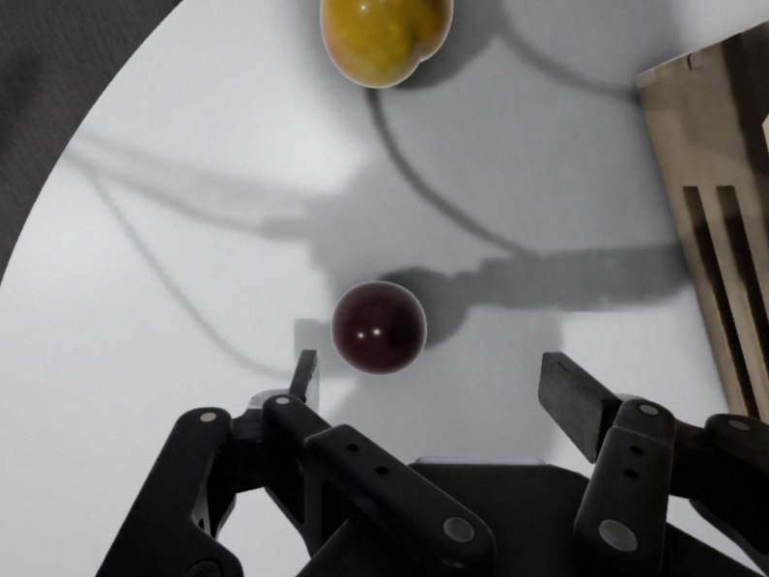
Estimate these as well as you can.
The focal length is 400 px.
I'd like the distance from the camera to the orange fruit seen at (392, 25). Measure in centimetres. 16.6 cm
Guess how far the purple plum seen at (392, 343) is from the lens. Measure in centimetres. 19.7 cm
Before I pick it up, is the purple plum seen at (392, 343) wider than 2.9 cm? yes
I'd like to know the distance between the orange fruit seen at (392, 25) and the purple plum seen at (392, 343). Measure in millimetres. 141 mm
